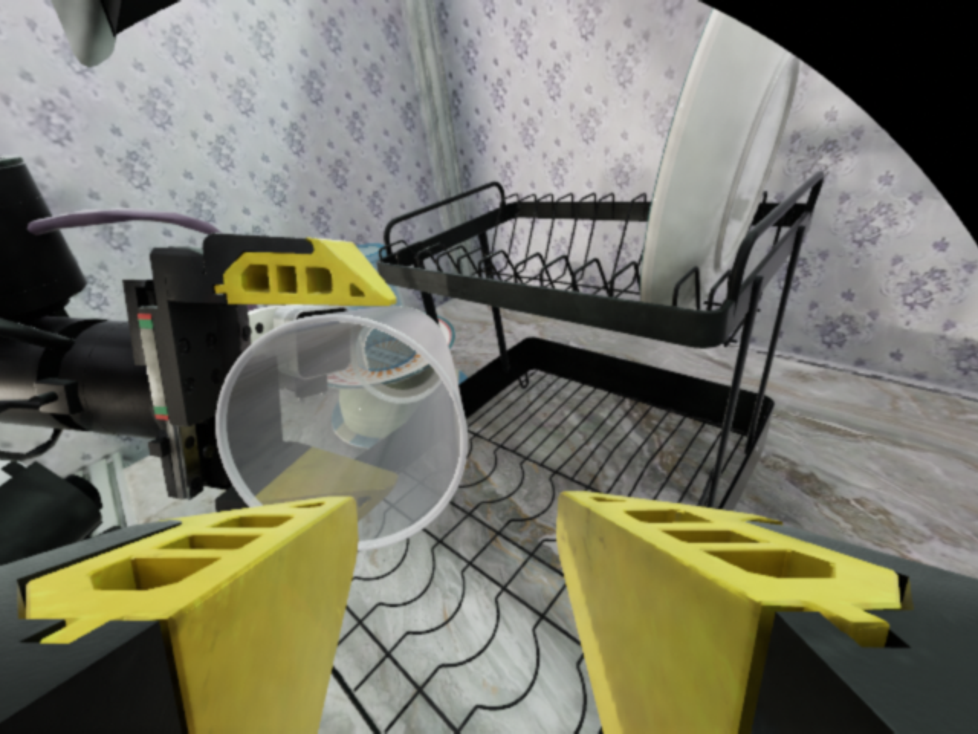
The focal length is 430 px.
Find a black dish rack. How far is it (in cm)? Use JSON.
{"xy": [662, 392], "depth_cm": 47.3}
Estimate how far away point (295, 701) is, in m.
0.06
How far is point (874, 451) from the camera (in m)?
0.41
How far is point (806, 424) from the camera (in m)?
0.45
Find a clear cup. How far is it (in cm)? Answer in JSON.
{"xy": [399, 409], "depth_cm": 26.5}
